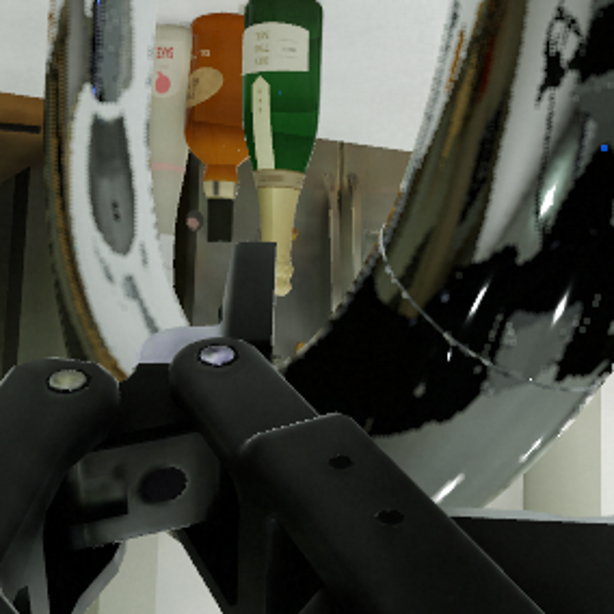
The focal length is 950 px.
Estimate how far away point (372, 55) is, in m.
1.216
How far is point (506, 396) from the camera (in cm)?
11.9
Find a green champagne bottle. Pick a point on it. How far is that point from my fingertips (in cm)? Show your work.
Where the fingertips would meet: pixel (453, 283), depth ≈ 17.1 cm
Green champagne bottle: pixel (269, 96), depth ≈ 98.2 cm
Ahead = object depth - fingertip depth = 98.2 - 17.1 = 81.1 cm
Right of the fingertips ≈ -4.3 cm
Down from the fingertips ≈ -14.2 cm
Total distance = √(ahead² + right² + down²) = √(81.1² + (-4.3)² + (-14.2)²) = 82.4 cm
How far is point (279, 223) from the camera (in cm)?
99.4
